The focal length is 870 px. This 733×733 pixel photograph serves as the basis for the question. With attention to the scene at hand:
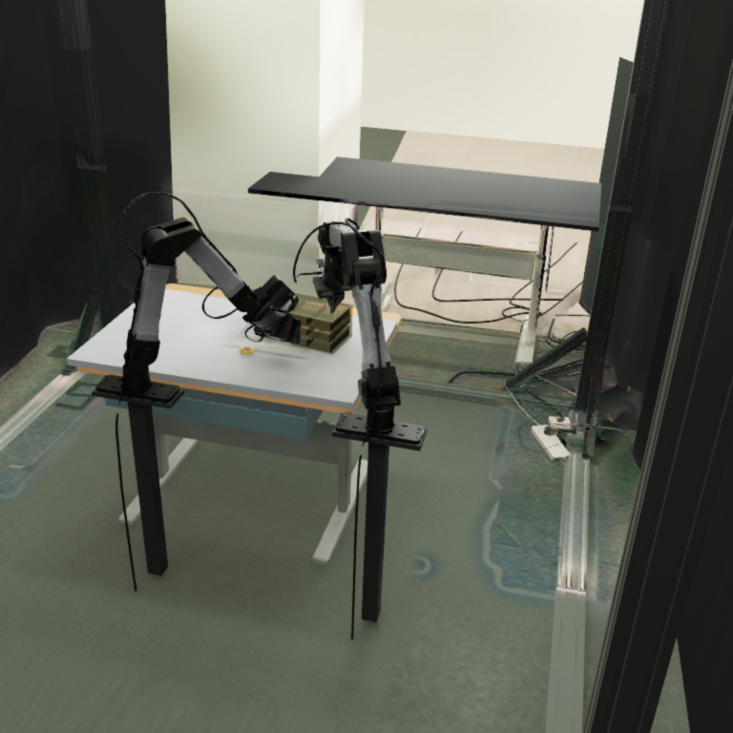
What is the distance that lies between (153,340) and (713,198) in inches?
59.85

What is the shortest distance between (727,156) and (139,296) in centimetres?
151.4

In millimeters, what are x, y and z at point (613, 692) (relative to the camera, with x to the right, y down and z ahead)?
(323, 427, 1138)

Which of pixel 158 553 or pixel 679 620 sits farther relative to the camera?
pixel 158 553

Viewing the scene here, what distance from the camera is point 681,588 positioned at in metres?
1.029

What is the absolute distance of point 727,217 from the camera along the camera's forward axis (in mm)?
827

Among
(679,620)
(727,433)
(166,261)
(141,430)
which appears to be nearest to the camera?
(727,433)

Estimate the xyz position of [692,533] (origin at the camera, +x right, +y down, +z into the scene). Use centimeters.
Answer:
(37.2, 19.0, 99.1)

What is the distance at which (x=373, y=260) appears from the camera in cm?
200.6

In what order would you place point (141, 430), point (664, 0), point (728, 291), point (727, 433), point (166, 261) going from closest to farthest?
point (728, 291)
point (727, 433)
point (166, 261)
point (141, 430)
point (664, 0)

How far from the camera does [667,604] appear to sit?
1.051 m

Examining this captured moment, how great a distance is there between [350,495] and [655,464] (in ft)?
6.076

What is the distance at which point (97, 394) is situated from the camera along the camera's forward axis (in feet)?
7.044

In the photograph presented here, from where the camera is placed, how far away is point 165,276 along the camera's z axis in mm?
2028

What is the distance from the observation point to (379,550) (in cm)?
217.4

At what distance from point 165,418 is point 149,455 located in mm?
488

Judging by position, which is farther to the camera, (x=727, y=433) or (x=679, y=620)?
(x=679, y=620)

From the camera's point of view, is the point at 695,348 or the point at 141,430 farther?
the point at 141,430

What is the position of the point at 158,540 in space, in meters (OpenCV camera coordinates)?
(-0.566, 0.475, 2.366)

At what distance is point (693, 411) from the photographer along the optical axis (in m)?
0.922

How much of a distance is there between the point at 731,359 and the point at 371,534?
138.5cm

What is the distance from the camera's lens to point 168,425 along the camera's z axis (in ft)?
8.916

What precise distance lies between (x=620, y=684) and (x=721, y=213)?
0.632 metres
